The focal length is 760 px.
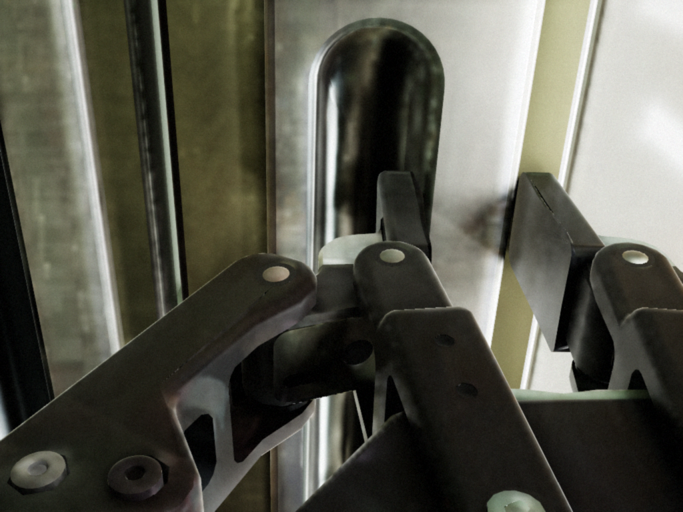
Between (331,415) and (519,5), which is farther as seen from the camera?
(331,415)

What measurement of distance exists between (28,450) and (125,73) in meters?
0.097

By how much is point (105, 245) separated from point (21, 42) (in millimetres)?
47

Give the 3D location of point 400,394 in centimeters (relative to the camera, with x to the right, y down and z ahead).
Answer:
(0.7, 1.6, 9.1)

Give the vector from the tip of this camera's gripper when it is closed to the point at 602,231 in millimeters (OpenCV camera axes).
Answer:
(36, 4, 16)

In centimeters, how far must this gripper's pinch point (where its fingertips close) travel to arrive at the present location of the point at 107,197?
7.9

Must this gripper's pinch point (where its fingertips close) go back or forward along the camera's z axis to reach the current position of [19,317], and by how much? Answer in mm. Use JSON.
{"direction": "forward", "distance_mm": 31}

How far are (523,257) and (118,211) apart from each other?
0.294 ft

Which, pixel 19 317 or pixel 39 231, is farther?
pixel 19 317

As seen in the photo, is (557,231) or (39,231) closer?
(557,231)

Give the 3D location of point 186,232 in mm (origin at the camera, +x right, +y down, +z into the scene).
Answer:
(-34, -5, 168)

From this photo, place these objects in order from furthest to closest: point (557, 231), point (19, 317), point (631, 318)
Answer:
point (19, 317)
point (557, 231)
point (631, 318)

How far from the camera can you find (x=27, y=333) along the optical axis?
200 mm

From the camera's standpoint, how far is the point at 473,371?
0.088 m

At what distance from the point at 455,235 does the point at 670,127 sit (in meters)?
0.055

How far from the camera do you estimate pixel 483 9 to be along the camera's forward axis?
14.2 cm

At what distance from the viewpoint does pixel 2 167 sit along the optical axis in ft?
0.580

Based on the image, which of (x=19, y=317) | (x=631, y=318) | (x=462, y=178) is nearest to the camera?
(x=631, y=318)

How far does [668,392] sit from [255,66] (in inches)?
3.91

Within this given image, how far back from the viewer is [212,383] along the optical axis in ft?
0.320

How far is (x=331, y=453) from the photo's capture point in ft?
0.703

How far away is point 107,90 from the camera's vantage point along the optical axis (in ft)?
0.520

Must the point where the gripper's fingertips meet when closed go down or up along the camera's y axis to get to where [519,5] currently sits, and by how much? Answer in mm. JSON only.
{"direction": "up", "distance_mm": 37}

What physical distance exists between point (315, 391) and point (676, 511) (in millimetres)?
58

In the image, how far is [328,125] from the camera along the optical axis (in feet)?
0.540

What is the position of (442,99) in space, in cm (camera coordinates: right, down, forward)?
(2.0, -3.1, 15.0)

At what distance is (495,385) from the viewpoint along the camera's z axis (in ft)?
0.281
